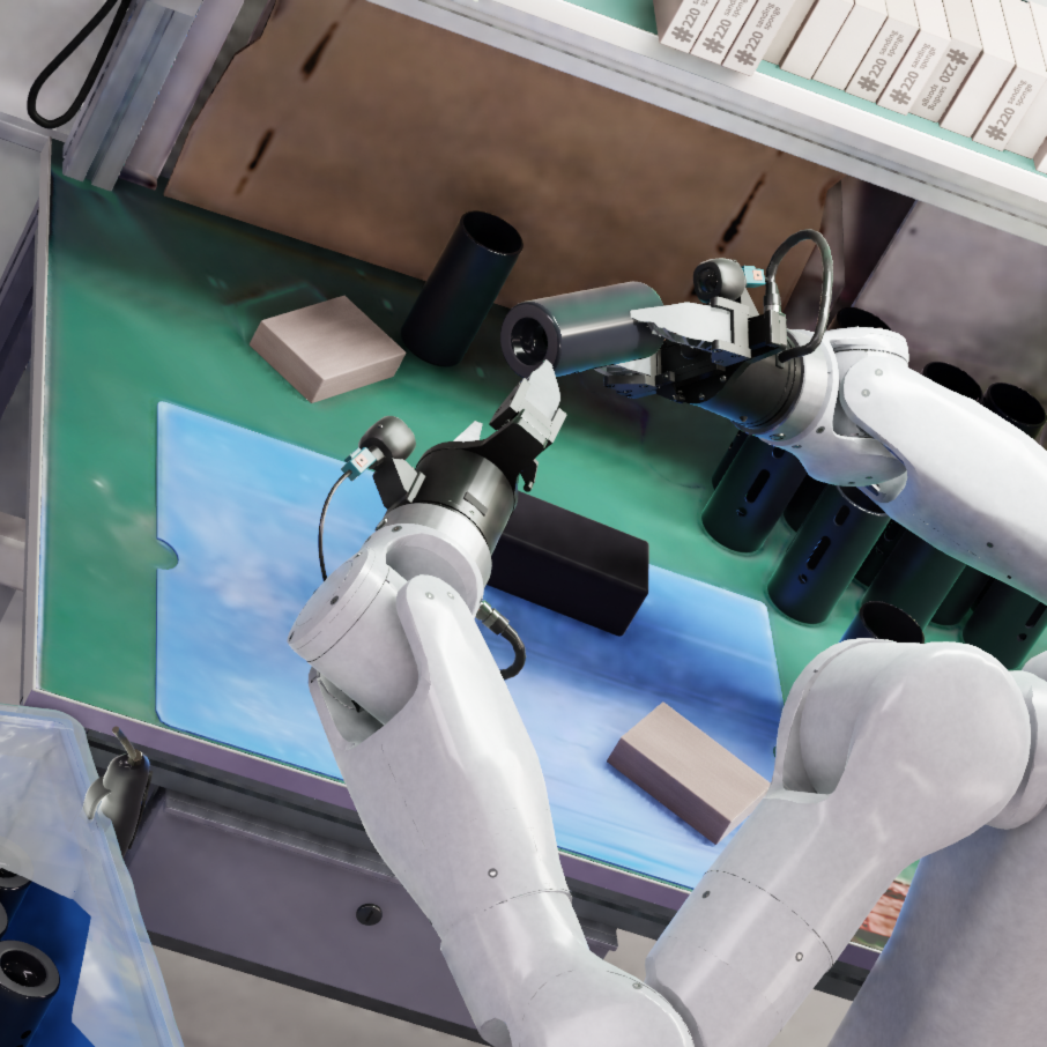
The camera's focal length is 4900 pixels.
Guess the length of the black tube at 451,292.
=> 0.12 m.
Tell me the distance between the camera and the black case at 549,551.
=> 3.48 m.
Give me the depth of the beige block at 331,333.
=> 3.62 m.
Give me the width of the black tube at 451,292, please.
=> 0.05 m.
